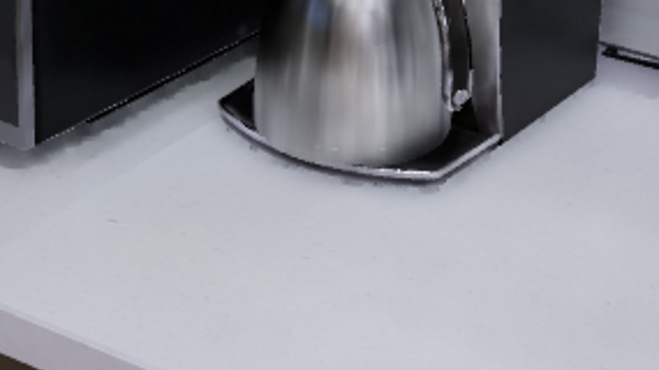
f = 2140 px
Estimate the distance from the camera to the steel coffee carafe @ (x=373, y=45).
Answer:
roughly 5.1 ft
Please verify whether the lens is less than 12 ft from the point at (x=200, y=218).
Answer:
yes
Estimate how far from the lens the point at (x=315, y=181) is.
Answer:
roughly 5.3 ft
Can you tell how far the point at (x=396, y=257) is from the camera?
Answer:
roughly 4.9 ft
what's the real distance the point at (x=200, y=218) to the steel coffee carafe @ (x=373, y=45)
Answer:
roughly 0.6 ft
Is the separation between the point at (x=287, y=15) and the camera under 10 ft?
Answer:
yes
